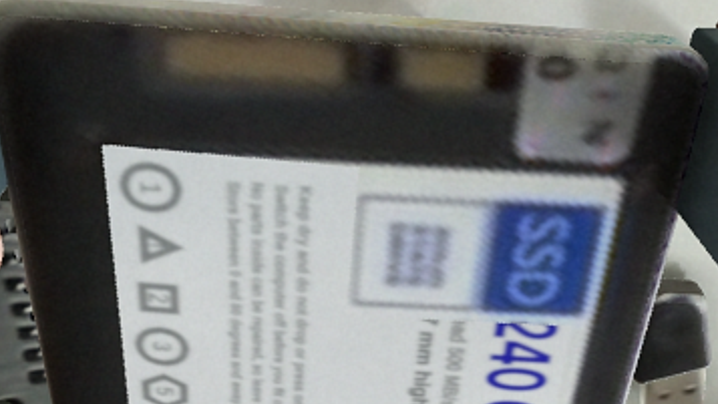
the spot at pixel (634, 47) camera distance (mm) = 89
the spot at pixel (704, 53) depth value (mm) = 91
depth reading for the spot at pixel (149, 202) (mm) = 96
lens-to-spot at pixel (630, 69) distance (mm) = 89
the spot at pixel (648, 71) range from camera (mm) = 90
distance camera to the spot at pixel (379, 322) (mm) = 103
